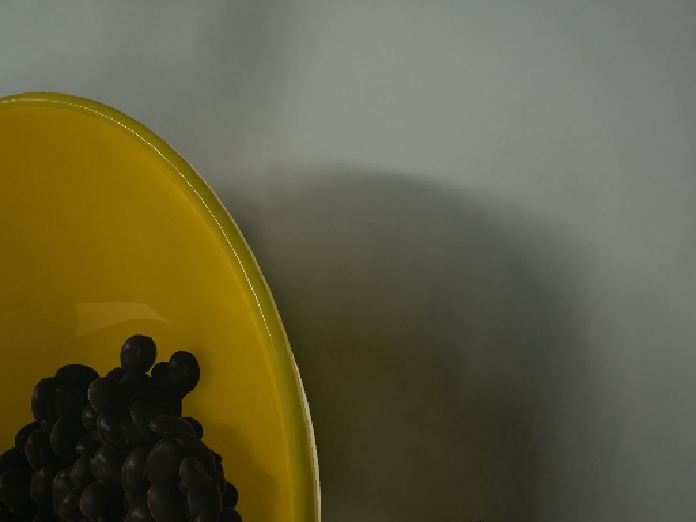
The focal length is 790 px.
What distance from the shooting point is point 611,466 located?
0.427 feet

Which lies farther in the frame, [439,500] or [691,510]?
[439,500]

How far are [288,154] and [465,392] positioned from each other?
6.5 centimetres

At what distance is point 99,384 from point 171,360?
0.016 metres

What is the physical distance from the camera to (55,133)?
151 millimetres

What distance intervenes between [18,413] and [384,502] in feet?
0.335

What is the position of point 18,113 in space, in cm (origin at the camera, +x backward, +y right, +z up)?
(-14.9, -6.2, 2.8)

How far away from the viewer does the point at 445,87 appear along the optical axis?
0.507 ft

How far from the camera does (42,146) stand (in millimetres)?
157

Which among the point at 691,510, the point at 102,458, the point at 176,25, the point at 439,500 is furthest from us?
the point at 176,25

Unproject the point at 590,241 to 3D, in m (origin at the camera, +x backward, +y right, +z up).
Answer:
(-0.136, 0.042, 0.003)

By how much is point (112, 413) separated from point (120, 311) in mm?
28

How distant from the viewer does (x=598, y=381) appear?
0.133m

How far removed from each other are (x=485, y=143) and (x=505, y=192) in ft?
0.034

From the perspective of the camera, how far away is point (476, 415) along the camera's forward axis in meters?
0.144

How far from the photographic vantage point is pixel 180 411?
0.177 m

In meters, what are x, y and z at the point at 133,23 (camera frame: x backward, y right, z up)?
(-0.206, -0.056, 0.062)

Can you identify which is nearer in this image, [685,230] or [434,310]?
[685,230]

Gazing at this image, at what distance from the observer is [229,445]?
16.9 centimetres

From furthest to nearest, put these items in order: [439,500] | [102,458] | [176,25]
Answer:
[176,25], [102,458], [439,500]

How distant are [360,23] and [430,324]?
0.215 feet

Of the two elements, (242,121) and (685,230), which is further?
(242,121)

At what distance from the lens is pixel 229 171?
0.183 meters
